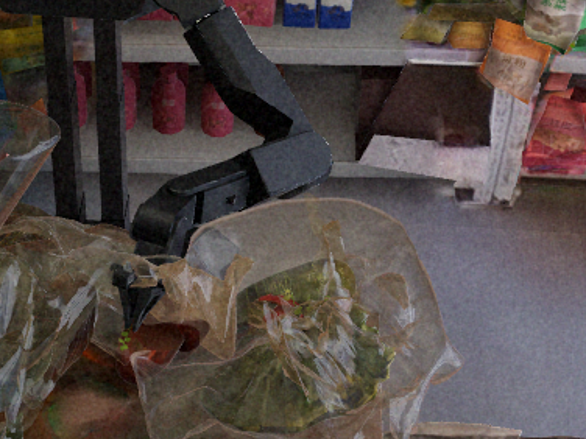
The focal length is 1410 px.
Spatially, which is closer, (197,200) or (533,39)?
(197,200)

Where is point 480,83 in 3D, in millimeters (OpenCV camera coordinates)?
(470, -342, 3533)

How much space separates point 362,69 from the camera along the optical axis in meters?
3.581

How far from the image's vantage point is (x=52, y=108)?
269.5 cm

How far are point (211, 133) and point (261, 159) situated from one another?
1.501 meters

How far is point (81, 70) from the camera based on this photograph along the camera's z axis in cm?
378.7

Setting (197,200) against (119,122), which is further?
(119,122)

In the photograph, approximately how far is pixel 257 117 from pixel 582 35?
128.4 centimetres

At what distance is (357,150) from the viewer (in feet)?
12.237

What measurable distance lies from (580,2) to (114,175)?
114.9 cm

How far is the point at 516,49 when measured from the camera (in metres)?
3.372

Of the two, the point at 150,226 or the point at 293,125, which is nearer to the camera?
the point at 150,226

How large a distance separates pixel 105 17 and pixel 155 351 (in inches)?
22.51

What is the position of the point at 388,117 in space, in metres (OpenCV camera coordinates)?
(0.246, -0.262, 3.622)

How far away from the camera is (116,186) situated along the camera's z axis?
9.305 ft

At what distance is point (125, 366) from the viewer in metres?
2.328

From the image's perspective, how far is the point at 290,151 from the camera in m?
2.337

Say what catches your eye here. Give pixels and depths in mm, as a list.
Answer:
- clear plastic bag (353,273): 2387 mm
- orange pouch (515,45): 3370 mm
